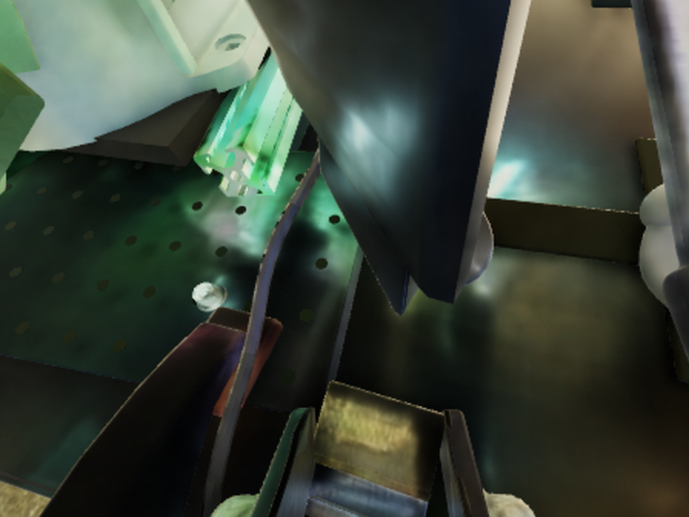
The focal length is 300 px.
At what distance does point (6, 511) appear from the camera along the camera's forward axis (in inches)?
38.37

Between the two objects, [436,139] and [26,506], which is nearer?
[436,139]

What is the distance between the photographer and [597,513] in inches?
3.19

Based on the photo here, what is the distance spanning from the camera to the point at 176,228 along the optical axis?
0.179 metres

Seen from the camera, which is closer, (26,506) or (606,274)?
(606,274)

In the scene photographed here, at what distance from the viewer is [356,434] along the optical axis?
100 millimetres

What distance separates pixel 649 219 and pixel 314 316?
0.152 m

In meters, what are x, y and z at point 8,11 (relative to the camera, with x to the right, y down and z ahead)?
(-0.093, -0.070, 0.113)

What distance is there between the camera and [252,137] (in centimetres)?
15.7

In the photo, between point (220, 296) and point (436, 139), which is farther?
point (220, 296)

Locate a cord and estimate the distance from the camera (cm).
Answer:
(272, 251), 11.1 cm

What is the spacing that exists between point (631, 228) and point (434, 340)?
110mm

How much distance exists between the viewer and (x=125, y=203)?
19.8cm

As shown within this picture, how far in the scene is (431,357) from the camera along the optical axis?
0.122 m

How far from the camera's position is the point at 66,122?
0.548ft

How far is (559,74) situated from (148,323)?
0.283 m

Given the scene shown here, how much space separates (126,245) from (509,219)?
197mm

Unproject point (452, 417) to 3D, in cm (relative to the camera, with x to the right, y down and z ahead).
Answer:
(3.7, 5.3, 9.0)
